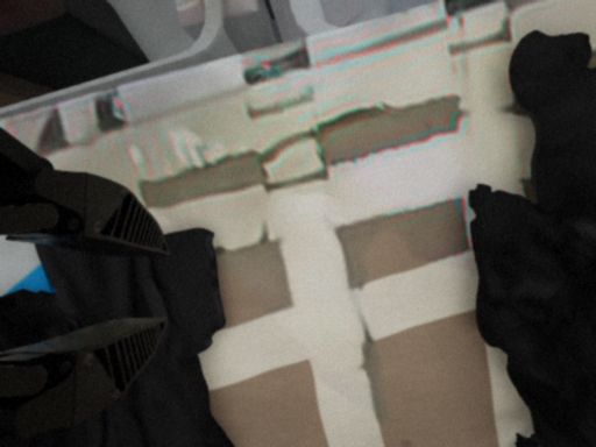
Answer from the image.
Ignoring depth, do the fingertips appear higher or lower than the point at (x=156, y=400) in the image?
Higher.
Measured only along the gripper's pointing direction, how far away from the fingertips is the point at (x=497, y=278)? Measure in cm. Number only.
8.3
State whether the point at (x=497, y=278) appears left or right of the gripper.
right
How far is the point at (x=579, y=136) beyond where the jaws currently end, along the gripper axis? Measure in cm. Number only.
5.9
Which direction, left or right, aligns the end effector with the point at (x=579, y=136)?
right
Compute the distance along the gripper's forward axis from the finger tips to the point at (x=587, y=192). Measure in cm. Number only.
6.9
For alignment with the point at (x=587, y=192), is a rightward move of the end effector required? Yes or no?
Yes.
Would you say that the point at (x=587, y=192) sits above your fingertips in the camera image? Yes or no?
Yes.
